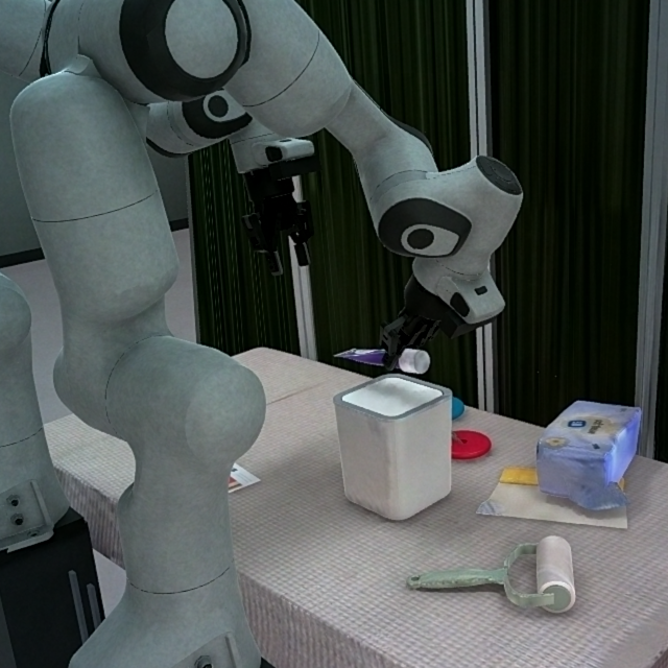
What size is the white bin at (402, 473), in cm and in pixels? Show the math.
Physical size: about 22.5 cm
Edges: (392, 373), (392, 519)
Apparent size = 519 - 373 = 146 px
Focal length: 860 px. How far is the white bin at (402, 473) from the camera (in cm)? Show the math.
Distance = focal length * physical size / apparent size = 860 * 22.5 / 146 = 132.5 cm
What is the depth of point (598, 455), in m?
1.233
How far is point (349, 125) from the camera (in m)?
1.016
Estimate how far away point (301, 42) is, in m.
0.812
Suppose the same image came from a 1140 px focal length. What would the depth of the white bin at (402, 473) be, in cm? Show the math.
Distance = focal length * physical size / apparent size = 1140 * 22.5 / 146 = 175.7 cm
